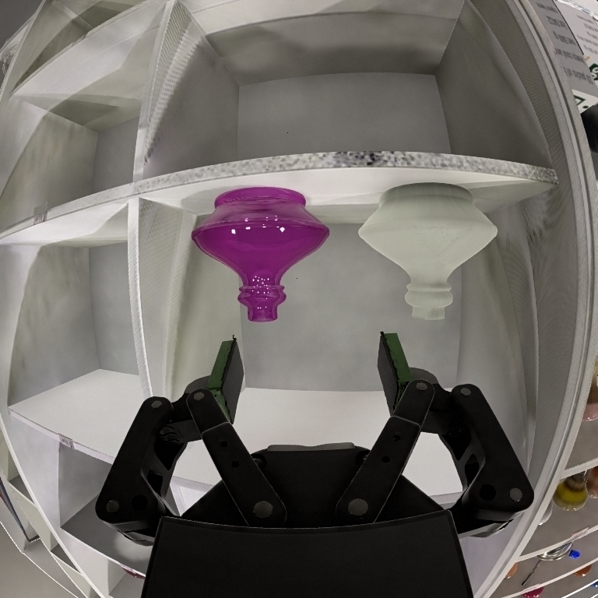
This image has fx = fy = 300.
What is the distance between the camera and the magenta bottle at (278, 241)? Answer: ~0.251 metres
How far back from the lens is the pale grey-green bottle at (422, 223)? Answer: ~0.216 metres
Is the surface at (371, 536) at a shallower depth than the surface at (470, 405)? Reply YES or NO. Answer: YES
need distance the pale grey-green bottle at (422, 223) to the surface at (435, 297) Answer: ~0.080 metres
